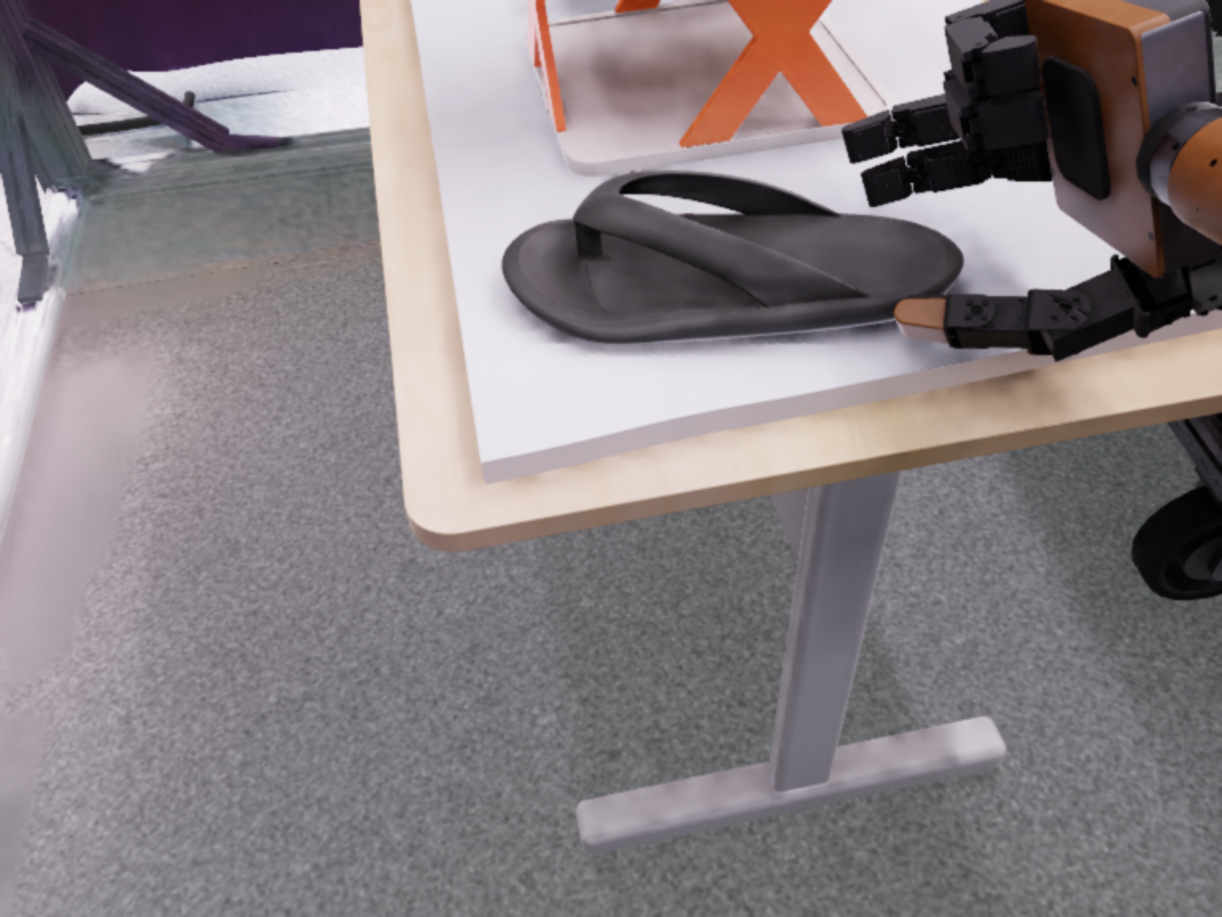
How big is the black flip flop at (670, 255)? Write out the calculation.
True size ≈ 28.5 cm
Opposite edges: (501, 262), (956, 244)
Size in pixels = √((956 - 501)² + (262 - 244)²) = 455 px
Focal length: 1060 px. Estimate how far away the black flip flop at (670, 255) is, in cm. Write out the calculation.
Distance = focal length × true size / size in pixels = 1060 × 28.5 / 455 = 66.4 cm
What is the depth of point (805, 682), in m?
0.912
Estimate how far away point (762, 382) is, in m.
0.621
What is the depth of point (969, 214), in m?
0.727
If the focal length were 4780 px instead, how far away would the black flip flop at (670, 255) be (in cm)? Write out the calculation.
Distance = focal length × true size / size in pixels = 4780 × 28.5 / 455 = 299.4 cm
